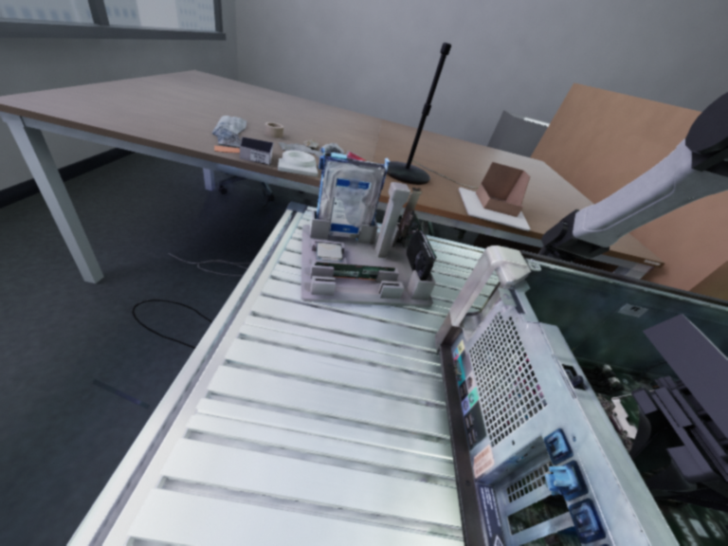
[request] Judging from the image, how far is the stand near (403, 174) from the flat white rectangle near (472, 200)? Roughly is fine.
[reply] I get 28cm.
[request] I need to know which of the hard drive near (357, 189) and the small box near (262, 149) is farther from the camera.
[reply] It's the small box.
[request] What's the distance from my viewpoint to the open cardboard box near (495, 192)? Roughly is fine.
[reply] Maybe 118cm.
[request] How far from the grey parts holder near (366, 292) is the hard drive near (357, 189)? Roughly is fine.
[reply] Close to 19cm.
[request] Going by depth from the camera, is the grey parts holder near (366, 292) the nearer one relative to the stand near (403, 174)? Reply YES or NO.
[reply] YES.
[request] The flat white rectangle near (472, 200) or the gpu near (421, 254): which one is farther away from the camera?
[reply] Farther: the flat white rectangle
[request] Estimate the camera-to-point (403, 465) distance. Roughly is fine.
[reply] Estimated at 30cm.
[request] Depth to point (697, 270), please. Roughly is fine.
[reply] It's about 103cm away.
